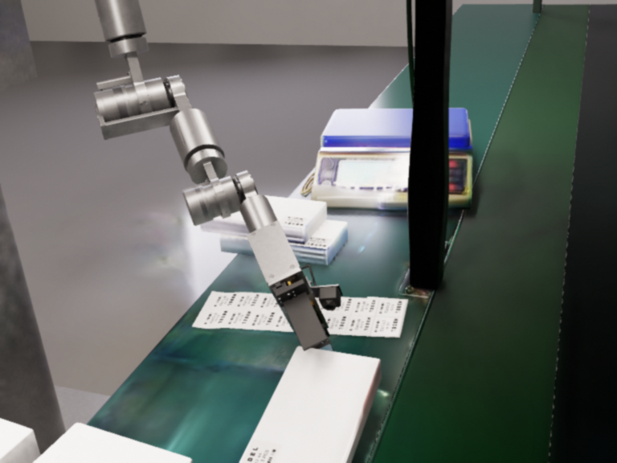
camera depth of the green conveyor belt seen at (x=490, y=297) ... 1.10m.
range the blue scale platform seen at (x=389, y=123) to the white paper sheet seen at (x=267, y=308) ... 0.59m.
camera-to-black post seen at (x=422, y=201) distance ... 1.05m.
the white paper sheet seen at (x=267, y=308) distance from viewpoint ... 1.11m.
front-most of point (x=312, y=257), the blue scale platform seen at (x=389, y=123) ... Point (x=312, y=257).
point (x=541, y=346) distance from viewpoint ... 0.99m.
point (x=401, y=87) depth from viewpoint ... 2.14m.
